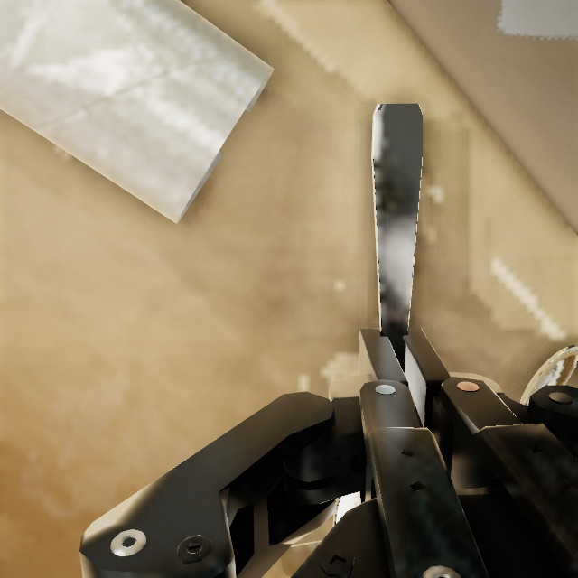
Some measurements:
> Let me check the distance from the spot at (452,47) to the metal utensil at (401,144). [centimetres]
2.6
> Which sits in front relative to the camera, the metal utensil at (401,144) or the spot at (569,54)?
spot at (569,54)
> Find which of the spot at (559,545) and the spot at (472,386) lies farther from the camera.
spot at (472,386)
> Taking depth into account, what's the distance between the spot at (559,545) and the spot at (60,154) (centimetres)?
15.7
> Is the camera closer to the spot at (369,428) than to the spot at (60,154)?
Yep.
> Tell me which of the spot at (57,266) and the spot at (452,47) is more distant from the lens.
spot at (57,266)
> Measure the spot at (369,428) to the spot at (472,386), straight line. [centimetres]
3.0
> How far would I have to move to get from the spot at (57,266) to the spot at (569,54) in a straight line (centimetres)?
14.9
